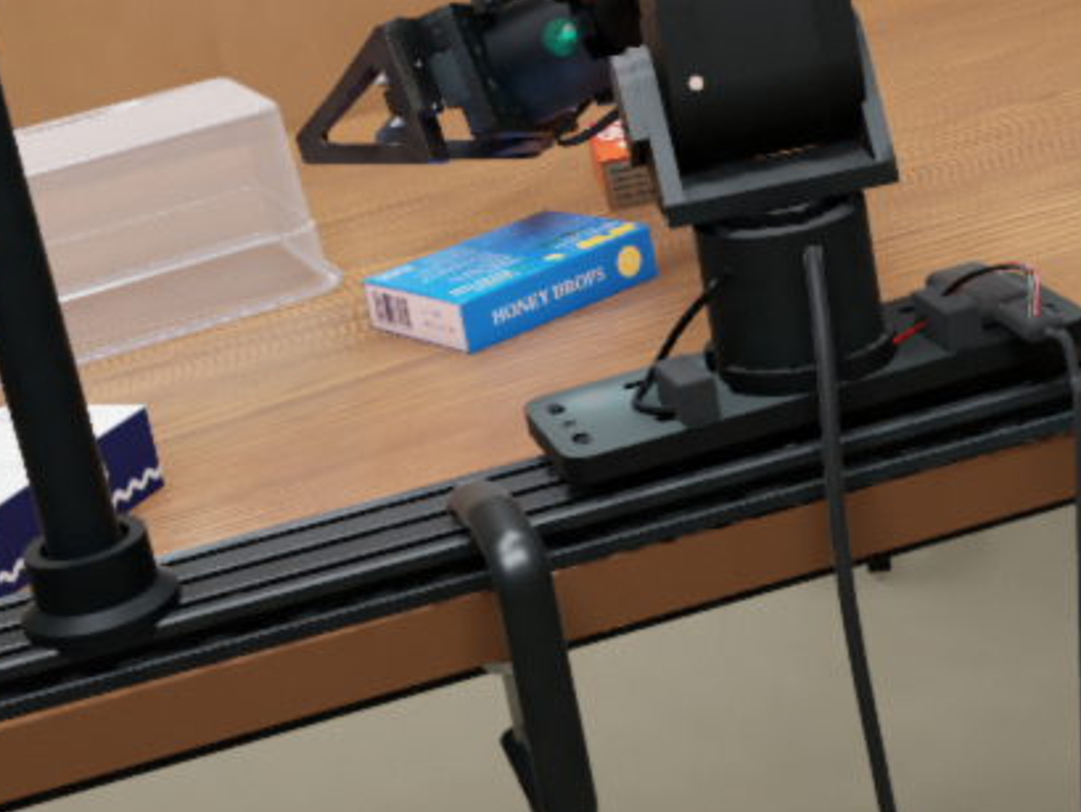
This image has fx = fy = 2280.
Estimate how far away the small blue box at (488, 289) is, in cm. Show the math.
Actual size ≈ 13.5 cm
Opposite edges: (383, 330), (649, 227)
Size in the image = √((649 − 383)² + (330 − 227)²) = 285 px
Depth = focal length × actual size ÷ size in the image = 2280 × 13.5 ÷ 285 = 108.0 cm
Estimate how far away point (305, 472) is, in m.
0.928
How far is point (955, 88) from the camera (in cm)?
132.0
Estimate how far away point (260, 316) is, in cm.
114.9
